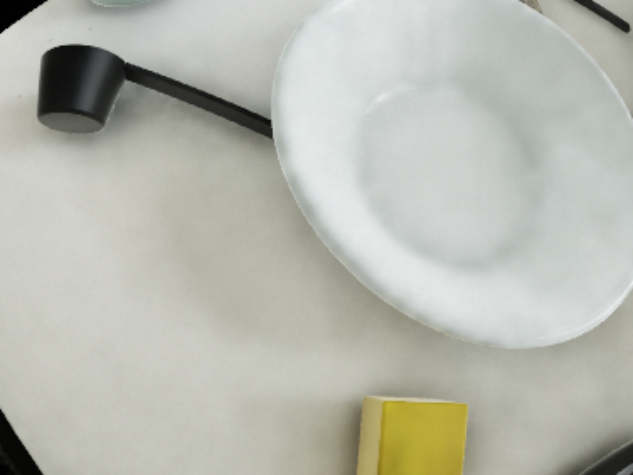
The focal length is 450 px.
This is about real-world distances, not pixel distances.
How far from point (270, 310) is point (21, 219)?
105mm

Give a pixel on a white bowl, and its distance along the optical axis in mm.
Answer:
[477, 199], 166 mm

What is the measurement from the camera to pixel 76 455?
0.415 ft

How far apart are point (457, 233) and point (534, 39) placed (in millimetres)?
89

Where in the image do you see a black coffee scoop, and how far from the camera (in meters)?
(73, 86), 0.136 meters

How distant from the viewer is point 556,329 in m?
0.12

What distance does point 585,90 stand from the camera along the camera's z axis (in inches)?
6.08

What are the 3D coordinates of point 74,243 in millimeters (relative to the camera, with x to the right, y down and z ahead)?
(-88, -1, 149)

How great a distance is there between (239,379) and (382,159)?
3.73 inches

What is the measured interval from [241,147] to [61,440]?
0.414ft

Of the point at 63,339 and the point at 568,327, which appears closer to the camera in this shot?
the point at 568,327

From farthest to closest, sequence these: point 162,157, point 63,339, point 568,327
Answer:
point 162,157, point 63,339, point 568,327

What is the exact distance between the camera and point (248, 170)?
0.16 m

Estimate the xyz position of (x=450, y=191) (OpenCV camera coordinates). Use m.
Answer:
(0.050, -0.019, 0.165)

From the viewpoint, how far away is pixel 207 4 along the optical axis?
0.19 meters

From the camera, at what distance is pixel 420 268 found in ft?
0.46

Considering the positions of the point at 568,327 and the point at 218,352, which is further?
the point at 218,352

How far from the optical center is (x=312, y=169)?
0.409 feet

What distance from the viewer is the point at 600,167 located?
15.2 centimetres
